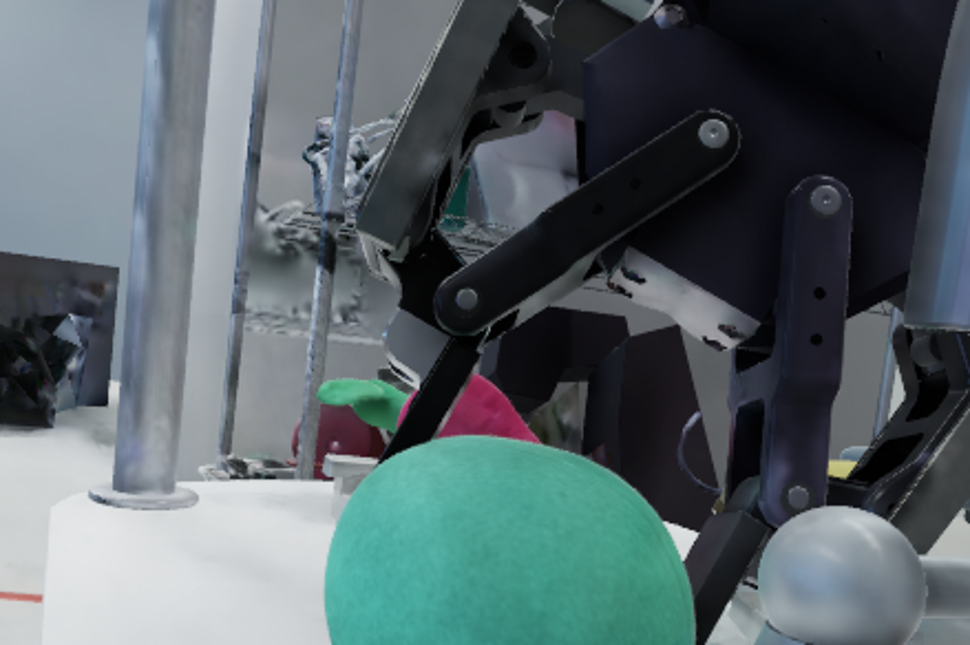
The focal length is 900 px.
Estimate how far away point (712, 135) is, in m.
0.175
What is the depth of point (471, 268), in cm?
17.3
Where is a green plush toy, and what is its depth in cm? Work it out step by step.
Pixel: (571, 601)
Opposite edges: (323, 608), (695, 608)
Apparent span = 695 - 323 = 372 px
Real span ≈ 6.4 cm
Depth = focal length * real span / apparent span = 900 * 6.4 / 372 = 15.5 cm
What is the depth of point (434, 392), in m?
0.173
